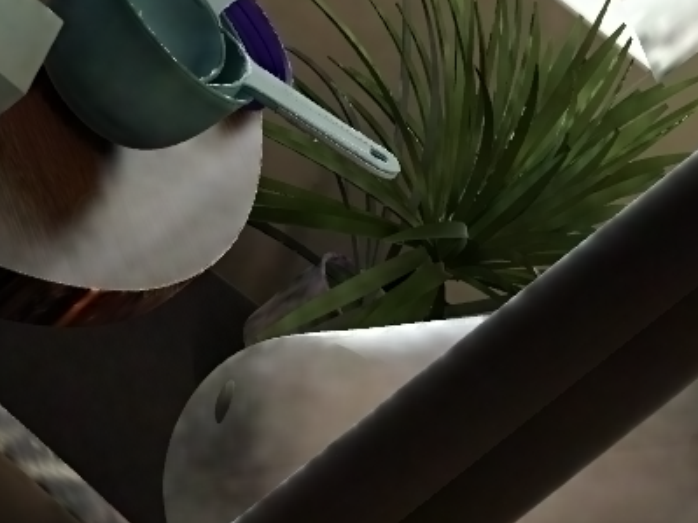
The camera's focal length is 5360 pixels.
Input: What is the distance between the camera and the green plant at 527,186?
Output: 3.38 m.
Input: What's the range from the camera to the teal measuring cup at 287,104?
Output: 2.19 m.
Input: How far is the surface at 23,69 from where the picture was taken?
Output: 1.99 m.
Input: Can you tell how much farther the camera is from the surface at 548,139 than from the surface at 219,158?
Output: 1.28 m.
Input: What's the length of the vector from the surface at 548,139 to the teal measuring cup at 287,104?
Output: 1.39 m.
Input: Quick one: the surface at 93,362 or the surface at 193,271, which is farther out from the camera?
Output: The surface at 93,362.
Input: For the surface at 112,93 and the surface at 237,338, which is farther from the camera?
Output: The surface at 237,338.
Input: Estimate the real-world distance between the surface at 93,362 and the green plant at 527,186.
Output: 0.31 m.
